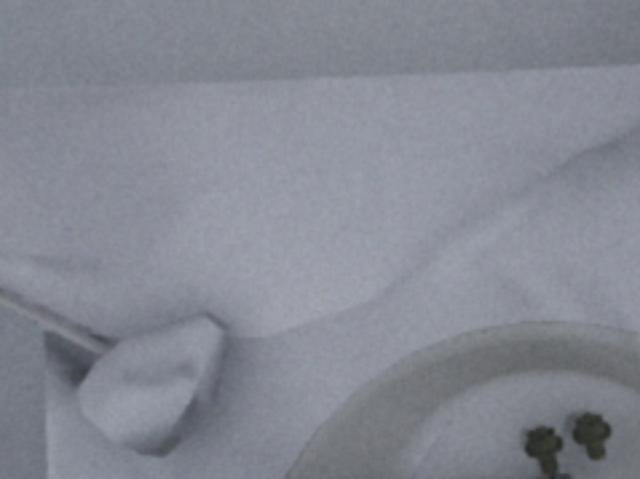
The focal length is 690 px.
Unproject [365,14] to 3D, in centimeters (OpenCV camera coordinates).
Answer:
(1.3, -5.9, 18.9)

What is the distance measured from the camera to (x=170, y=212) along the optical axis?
0.473ft

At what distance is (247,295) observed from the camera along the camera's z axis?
0.475 feet

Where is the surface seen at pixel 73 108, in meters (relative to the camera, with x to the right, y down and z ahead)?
(-0.044, -0.024, 0.141)

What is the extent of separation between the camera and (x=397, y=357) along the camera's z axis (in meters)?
0.138

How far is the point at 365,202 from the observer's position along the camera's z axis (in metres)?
0.133

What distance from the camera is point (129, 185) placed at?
0.473ft

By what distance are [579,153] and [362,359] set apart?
0.194ft

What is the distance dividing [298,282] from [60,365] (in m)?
0.055

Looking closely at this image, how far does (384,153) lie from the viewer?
0.128 metres

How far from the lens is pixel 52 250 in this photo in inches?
6.04

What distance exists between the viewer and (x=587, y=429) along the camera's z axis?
12.0 cm

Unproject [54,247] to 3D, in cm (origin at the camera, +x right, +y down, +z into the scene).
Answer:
(-5.2, 0.2, 15.3)

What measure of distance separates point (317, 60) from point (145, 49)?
0.160 feet

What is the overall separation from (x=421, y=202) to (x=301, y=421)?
0.052m

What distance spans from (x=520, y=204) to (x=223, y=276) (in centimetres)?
6.1

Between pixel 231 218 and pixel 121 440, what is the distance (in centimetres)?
4.6

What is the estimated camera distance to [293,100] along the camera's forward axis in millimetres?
128
